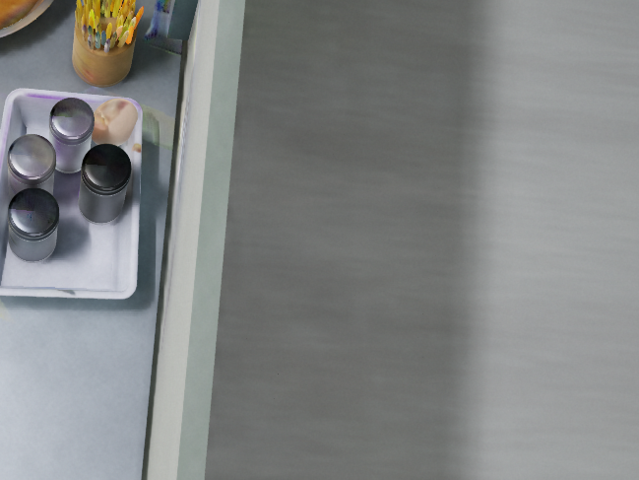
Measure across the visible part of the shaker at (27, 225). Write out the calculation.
Physical size ≈ 6.8 cm
Edges: (8, 225), (57, 225)
Apparent size = 57 − 8 = 49 px
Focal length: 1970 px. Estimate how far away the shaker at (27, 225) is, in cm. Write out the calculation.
Distance = focal length × physical size / apparent size = 1970 × 6.8 / 49 = 273.4 cm
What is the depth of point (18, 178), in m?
2.768
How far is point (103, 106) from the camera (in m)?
2.858
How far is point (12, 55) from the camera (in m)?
2.992
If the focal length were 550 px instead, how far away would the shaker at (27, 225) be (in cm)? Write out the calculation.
Distance = focal length × physical size / apparent size = 550 × 6.8 / 49 = 76.3 cm
